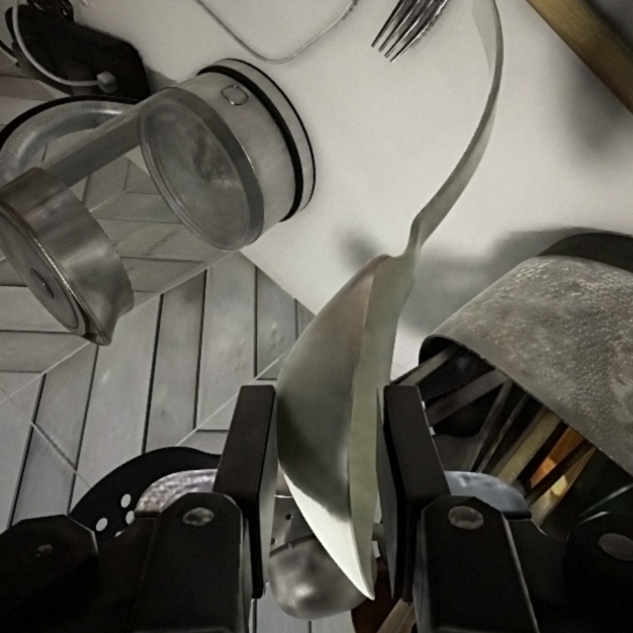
Question: The glass electric kettle located at x=86, y=254 is how far from the camera?
(A) 0.186 m
(B) 0.862 m
(C) 0.401 m
(D) 0.087 m
Answer: C

Question: Depth of the white utensil located at x=326, y=446 from the viewer?
(A) 0.044 m
(B) 0.067 m
(C) 0.102 m
Answer: C

Question: what is distance of point x=308, y=582 to the camera
(A) 0.386 m
(B) 0.274 m
Answer: B

Question: Is it point x=357, y=382 or point x=527, y=519 that's farther from the camera?
(A) point x=527, y=519
(B) point x=357, y=382
Answer: B

Question: How much distance separates the camera from point x=436, y=425?
(A) 0.619 m
(B) 0.350 m
Answer: B

Question: How much distance separates the camera from point x=350, y=107?
(A) 0.447 m
(B) 0.691 m
(C) 1.067 m
Answer: A

